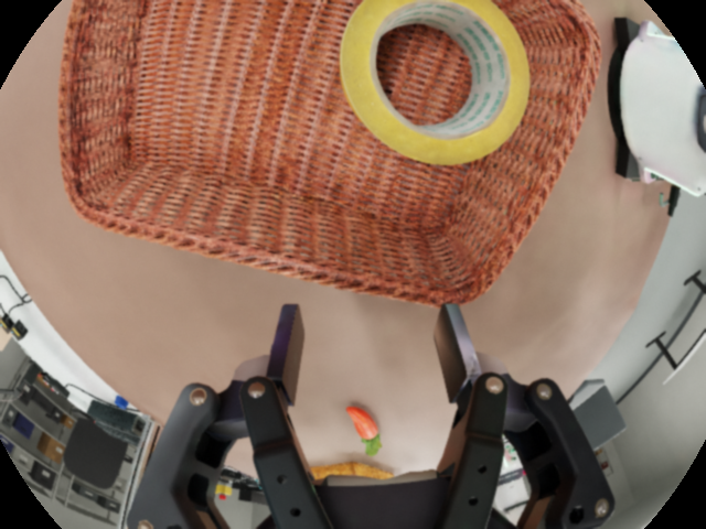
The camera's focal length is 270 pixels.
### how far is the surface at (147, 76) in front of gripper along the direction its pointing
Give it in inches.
3.8 in forward.

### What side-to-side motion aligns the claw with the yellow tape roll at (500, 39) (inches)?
Probably 2.9 in to the right.

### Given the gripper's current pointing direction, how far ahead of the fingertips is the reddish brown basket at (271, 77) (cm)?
Approximately 10.5 cm.

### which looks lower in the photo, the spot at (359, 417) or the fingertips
In the photo, the spot at (359, 417) appears lower than the fingertips.

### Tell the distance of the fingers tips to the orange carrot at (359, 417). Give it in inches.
That's about 13.8 in.

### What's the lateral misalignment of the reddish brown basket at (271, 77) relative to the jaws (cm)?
From here, 6.1 cm to the left.

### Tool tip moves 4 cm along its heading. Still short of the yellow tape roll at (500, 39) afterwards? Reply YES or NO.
YES

